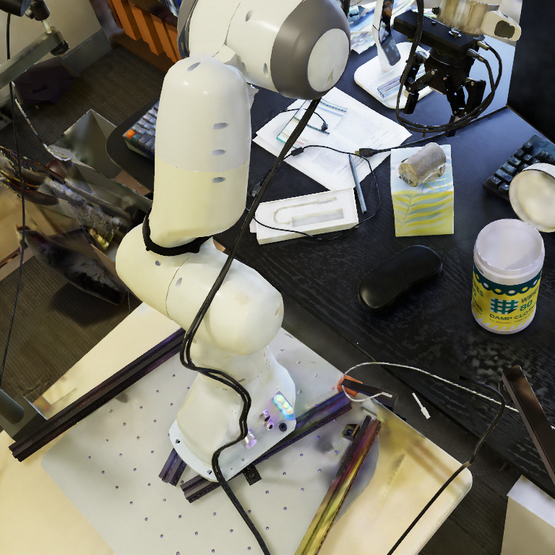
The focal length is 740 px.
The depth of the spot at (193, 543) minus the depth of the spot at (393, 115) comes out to -0.48 m.
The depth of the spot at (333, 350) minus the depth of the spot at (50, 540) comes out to 0.95 m.
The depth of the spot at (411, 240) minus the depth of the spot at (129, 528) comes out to 0.25 m.
